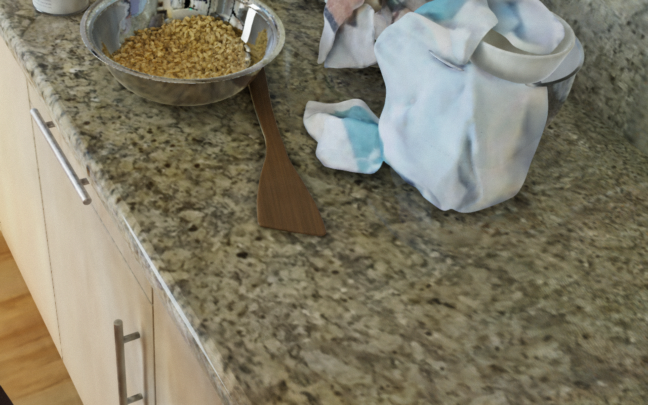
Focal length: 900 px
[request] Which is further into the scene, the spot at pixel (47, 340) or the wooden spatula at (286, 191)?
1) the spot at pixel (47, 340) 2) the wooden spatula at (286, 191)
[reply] 1
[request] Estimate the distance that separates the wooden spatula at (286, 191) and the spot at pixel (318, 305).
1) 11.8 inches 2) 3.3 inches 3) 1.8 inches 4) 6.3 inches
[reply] 4
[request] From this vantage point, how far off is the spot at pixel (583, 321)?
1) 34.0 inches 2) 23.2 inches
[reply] 1
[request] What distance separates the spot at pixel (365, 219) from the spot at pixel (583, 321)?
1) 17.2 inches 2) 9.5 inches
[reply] 2
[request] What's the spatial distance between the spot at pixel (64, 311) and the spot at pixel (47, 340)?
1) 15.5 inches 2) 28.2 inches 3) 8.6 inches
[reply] 1
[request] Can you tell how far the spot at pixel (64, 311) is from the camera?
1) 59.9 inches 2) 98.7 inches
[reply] 1
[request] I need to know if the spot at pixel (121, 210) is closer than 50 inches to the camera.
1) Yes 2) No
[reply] 1
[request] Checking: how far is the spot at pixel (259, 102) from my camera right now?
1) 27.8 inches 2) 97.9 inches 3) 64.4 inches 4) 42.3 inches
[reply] 4
